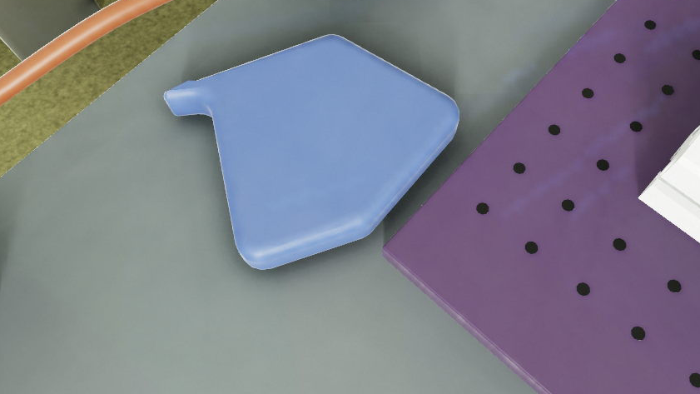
> Estimate the real-world distance between point column 383, row 221 and point column 98, row 289. Report lengths in cm.
12.6 cm
> Work out how far point column 383, row 221 is from the camera's viewpoint. Report lengths in cm.
27.6 cm
> Using depth, how far is point column 547, row 261 from point column 509, row 132, in cm?
5.9 cm
> Depth of point column 171, row 391 from the viewer, in cm?
25.2 cm
> Tell me how far into the scene point column 547, row 261 sits, measured from the camera. Report lengths in cm.
25.4 cm
